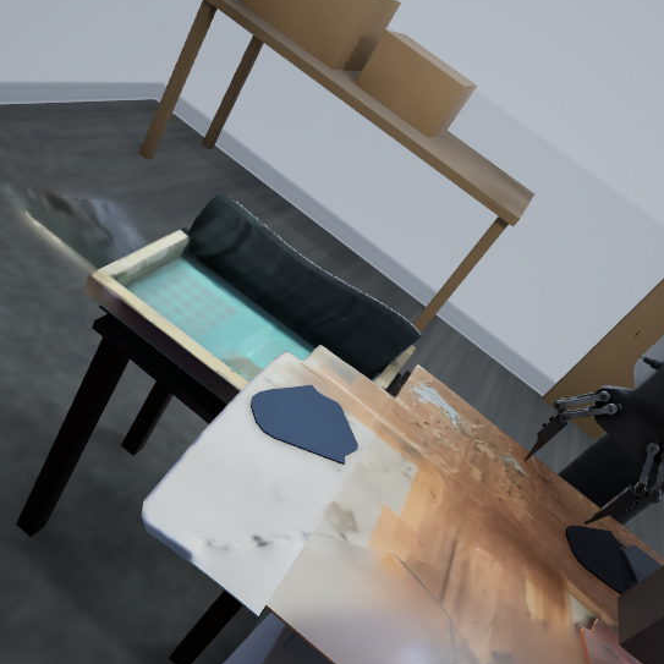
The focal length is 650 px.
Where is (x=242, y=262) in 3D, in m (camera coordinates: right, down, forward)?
(-0.168, -0.130, 1.212)

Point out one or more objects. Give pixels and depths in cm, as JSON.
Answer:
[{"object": "dark roll", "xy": [209, 224], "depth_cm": 121.9}]

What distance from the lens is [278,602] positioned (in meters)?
0.496

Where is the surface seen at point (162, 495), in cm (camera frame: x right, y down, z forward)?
(-13.9, 13.4, 52.1)

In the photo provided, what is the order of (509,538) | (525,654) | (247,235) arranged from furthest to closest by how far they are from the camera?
(247,235), (509,538), (525,654)

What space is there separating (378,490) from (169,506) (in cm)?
23.4

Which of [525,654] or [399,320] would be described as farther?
[399,320]

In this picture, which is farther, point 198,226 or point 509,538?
point 198,226

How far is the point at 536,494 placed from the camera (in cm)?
83.0

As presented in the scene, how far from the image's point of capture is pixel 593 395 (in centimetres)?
65.5

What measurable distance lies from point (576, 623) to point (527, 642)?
0.306 feet

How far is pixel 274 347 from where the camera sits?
1.165 metres

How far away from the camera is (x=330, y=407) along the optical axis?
0.727 metres

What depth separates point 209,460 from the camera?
578 mm

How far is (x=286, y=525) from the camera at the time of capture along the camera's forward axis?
561mm

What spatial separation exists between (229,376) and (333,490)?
427 mm

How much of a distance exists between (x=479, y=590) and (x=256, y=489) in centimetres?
24.7

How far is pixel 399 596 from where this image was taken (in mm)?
571
